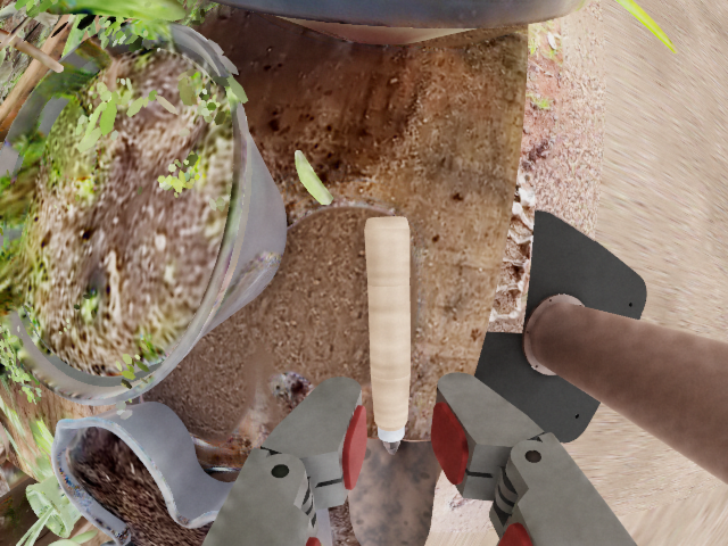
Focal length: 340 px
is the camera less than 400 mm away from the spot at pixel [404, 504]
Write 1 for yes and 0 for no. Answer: 1
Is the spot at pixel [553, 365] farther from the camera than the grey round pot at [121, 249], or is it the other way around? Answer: the spot at pixel [553, 365]
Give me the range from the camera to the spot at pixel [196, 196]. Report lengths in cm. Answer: 8.7 cm
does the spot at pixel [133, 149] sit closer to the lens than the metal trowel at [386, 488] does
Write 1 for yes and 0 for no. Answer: 1
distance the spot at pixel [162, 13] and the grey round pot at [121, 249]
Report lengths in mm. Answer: 83 mm
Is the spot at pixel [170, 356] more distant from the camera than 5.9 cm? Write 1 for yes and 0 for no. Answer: 1
